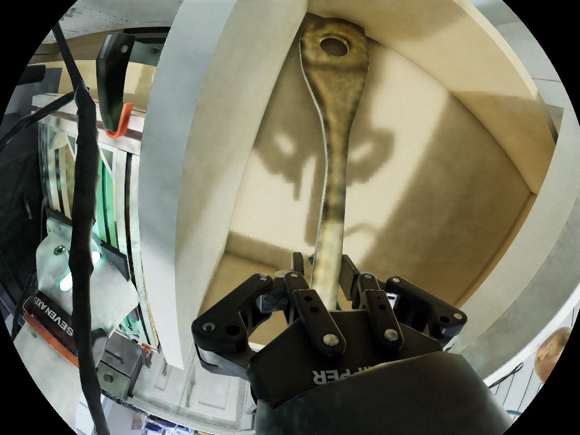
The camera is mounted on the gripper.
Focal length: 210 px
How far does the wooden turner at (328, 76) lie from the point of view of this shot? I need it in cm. 13.3 cm
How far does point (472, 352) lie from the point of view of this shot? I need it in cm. 8.0 cm
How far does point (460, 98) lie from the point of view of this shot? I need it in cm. 15.3 cm
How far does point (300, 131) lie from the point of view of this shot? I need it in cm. 19.1 cm
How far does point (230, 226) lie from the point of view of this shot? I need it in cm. 24.3 cm
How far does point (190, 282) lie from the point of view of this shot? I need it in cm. 11.4 cm
